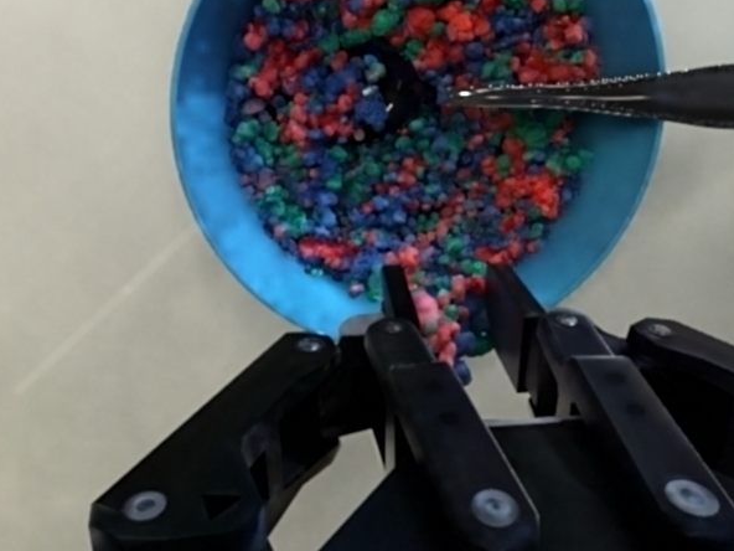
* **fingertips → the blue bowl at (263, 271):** 8.5cm.
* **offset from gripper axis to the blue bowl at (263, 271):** 6.0cm to the left; 1.4cm down.
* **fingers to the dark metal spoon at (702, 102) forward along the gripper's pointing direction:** 3.9cm.
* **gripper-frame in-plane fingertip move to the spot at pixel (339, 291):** 3.0cm to the left; 2.8cm down.
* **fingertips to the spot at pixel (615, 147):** 8.0cm to the right; 3.3cm up; 6.3cm forward.
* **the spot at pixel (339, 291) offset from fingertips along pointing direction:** 7.1cm.
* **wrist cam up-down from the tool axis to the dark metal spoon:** 5.3cm up.
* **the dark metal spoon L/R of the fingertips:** Right.
